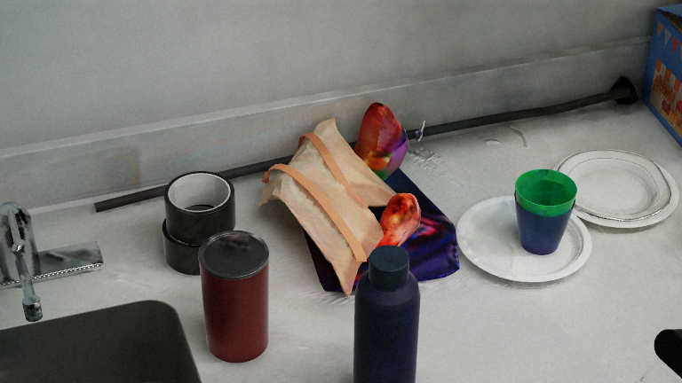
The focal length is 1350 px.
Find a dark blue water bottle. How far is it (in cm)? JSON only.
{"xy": [400, 311], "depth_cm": 146.8}
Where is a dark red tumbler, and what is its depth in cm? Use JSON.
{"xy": [239, 268], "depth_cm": 156.1}
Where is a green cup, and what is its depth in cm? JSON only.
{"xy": [551, 199], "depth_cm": 180.4}
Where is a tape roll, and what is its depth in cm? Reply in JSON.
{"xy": [184, 197], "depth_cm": 177.7}
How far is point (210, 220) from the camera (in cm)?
170.9
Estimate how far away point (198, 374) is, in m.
1.625
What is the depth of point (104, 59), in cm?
177.0
